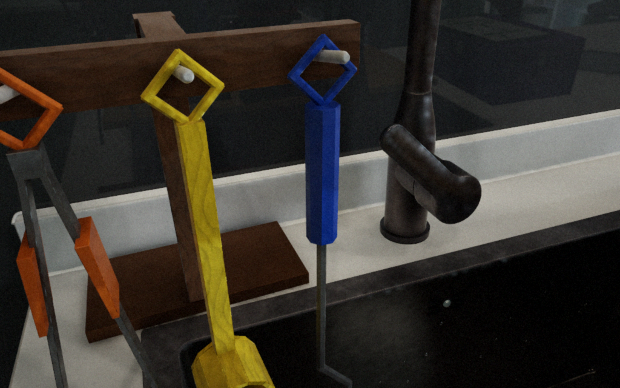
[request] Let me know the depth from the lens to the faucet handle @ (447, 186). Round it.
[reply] 14in
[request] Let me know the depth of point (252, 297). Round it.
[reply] 15in
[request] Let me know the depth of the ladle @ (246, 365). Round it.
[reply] 10in
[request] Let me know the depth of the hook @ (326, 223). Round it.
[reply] 9in
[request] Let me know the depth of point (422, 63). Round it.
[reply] 14in
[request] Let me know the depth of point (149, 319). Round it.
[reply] 14in
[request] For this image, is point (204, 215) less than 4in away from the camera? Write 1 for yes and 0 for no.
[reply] 0
